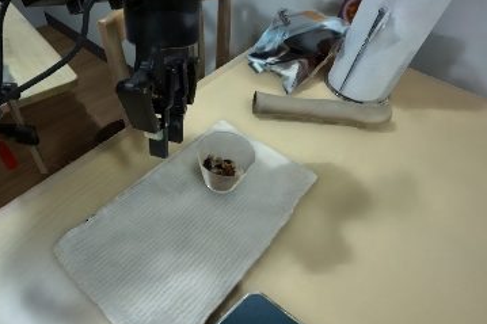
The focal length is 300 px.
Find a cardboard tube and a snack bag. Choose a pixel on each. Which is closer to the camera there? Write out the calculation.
Cardboard tube: at (365, 118), depth ~ 60.3 cm
Snack bag: at (282, 29), depth ~ 70.7 cm
Depths: 60.3 < 70.7
Closer to the camera: cardboard tube
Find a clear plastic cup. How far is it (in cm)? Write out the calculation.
Pixel: (234, 147)
Edge pixels: (202, 138), (242, 178)
Apparent span = sqrt((242 - 202)**2 + (178 - 138)**2) = 57 px
True span ~ 9.0 cm
Distance from the camera = focal length * true span / apparent span = 300 * 9.0 / 57 = 47.4 cm
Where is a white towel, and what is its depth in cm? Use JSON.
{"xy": [205, 250], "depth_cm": 41.2}
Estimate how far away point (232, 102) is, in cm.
65.0
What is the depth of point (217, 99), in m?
0.652
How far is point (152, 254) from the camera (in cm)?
40.2
